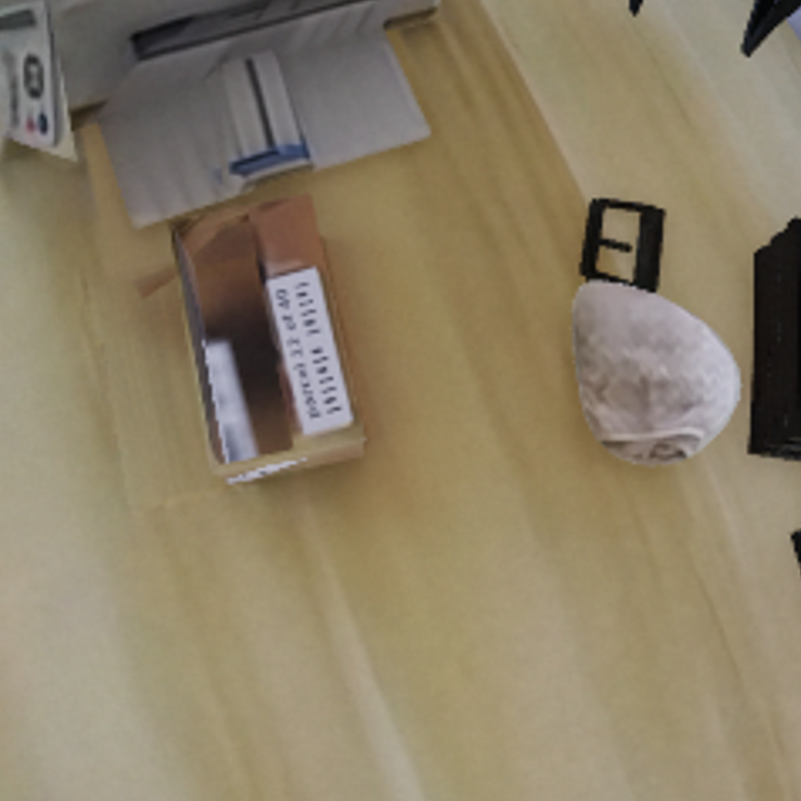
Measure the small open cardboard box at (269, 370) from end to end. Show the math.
True size ≈ 17.1 cm
Edges: (237, 206), (290, 470)
Size in pixels = sqrt((290 - 237)^2 + (470 - 206)^2) = 269 px
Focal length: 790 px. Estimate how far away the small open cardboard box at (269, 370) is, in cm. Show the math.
Depth = focal length * true size / size in pixels = 790 * 17.1 / 269 = 50.2 cm
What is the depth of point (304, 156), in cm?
58.2
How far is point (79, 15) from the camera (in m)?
0.479
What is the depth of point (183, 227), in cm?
49.6
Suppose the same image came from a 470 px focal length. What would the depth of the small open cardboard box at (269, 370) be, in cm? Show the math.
Depth = focal length * true size / size in pixels = 470 * 17.1 / 269 = 29.9 cm
